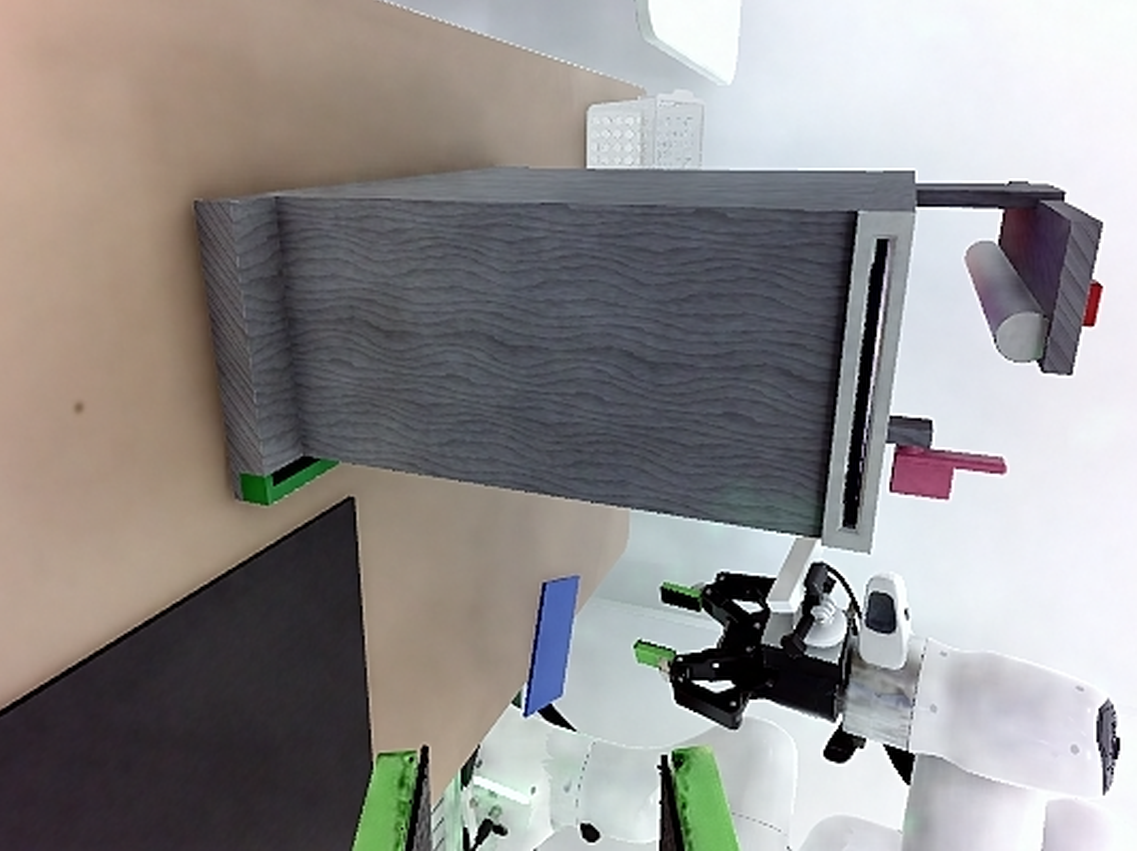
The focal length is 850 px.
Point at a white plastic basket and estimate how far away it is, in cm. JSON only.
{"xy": [623, 131], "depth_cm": 81.5}
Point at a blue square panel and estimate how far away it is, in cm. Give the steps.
Pixel: (557, 593)
Endpoints: (542, 707), (561, 578)
Span in pixels = √((561 - 542)² + (707 - 578)²) = 130 px
Actual span ≈ 14.0 cm
Distance from the camera = focal length · actual span / span in pixels = 850 · 14.0 / 130 = 91.5 cm
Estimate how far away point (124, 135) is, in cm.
34.8
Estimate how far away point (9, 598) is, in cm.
32.5
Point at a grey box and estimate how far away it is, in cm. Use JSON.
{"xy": [596, 291], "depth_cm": 35.4}
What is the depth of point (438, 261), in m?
0.38
